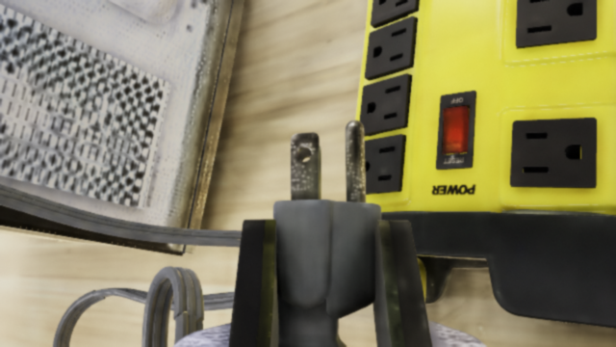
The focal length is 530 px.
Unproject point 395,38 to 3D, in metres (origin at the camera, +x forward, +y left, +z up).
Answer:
(0.248, -0.041, 0.064)

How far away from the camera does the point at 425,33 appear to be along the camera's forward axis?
24.1cm

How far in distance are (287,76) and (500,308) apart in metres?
0.204

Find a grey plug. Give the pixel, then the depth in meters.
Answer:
(345, 233), 0.115 meters

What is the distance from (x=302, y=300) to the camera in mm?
110

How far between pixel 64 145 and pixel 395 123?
0.587 ft

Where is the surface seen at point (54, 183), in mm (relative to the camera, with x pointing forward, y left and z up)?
(282, 136, -5)

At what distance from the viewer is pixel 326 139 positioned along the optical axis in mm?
322

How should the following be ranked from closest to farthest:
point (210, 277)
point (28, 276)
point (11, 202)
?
point (11, 202)
point (210, 277)
point (28, 276)

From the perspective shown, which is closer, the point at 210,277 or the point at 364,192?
the point at 364,192

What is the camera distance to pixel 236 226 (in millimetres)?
352

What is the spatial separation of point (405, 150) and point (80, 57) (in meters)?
0.190

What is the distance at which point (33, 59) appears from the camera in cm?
27.5

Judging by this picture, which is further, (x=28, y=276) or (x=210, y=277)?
(x=28, y=276)

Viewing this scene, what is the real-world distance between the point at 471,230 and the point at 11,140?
225mm

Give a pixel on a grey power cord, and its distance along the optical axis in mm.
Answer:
(170, 284), 189 mm

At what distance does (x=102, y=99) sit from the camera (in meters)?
0.305

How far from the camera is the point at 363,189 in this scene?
124 millimetres

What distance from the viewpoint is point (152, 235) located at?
233 mm
